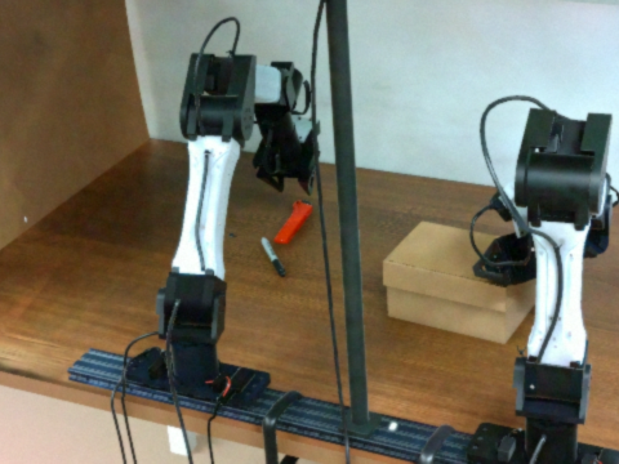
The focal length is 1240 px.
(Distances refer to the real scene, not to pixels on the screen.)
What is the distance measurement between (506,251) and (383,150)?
69.5cm

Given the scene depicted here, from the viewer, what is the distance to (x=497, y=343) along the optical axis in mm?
1816

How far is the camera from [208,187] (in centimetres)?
169.6

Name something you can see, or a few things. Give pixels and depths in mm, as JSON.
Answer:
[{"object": "red box cutter", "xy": [292, 222], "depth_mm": 2168}]

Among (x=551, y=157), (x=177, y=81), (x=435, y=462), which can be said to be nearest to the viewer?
(x=551, y=157)

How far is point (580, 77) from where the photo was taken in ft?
6.910

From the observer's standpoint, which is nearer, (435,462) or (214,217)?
(435,462)

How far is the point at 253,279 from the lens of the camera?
2.028 m

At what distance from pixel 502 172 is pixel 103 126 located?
77.6 centimetres

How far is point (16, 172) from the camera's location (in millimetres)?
2198

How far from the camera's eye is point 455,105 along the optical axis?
2232 millimetres

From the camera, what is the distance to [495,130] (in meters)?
2.221

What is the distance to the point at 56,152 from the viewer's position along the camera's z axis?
2296 millimetres

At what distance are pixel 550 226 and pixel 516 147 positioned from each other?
34.77 inches

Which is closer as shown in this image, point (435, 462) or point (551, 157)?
point (551, 157)

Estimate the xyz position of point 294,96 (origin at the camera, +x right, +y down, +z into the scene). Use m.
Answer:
(-0.024, -0.219, 2.004)

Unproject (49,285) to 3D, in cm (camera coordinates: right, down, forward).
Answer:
(-42.8, 8.8, 205.1)

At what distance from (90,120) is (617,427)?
1.214 m
